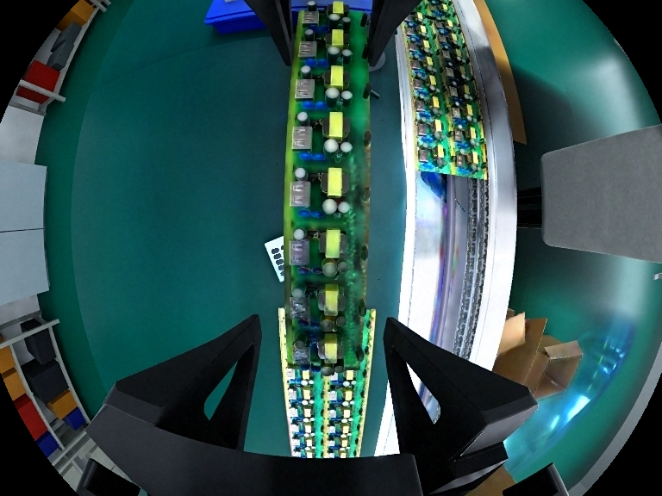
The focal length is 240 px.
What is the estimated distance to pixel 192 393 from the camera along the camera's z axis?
0.047m

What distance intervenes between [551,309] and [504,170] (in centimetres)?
139.2

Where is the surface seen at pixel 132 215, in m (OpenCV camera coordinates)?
(-0.242, -0.039, 0.226)

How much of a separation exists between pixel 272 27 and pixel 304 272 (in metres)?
0.128

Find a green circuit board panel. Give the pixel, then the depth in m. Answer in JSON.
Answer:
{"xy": [432, 87], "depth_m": 0.219}

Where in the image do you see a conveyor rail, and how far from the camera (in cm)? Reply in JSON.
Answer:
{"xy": [486, 341], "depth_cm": 26.0}

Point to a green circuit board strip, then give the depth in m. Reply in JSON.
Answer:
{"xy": [324, 243], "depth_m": 0.121}

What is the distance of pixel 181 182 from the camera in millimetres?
224

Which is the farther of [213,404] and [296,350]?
[213,404]

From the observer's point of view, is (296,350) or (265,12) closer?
(265,12)

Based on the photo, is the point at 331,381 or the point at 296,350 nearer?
the point at 296,350

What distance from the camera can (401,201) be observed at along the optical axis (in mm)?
231

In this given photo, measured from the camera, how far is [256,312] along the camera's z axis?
23.9 centimetres

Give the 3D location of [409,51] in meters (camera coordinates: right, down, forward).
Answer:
(0.097, -0.244, 0.222)

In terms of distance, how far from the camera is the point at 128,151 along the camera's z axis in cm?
21.7

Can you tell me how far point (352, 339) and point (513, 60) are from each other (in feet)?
5.636

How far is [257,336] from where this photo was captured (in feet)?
0.343

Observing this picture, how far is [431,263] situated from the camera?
34.6 centimetres

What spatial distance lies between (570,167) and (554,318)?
4.470ft

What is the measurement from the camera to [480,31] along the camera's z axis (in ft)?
0.705
